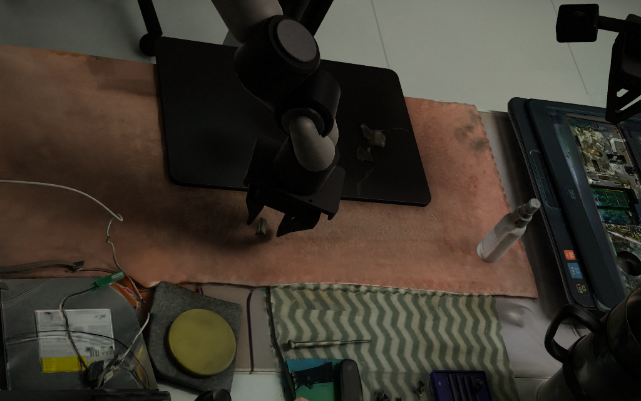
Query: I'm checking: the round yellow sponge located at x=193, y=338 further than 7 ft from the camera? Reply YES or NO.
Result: NO.
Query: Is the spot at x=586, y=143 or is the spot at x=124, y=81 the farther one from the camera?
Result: The spot at x=586, y=143.
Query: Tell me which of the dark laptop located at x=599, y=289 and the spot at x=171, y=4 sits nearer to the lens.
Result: The dark laptop located at x=599, y=289.
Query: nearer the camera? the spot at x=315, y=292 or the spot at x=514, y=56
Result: The spot at x=315, y=292.
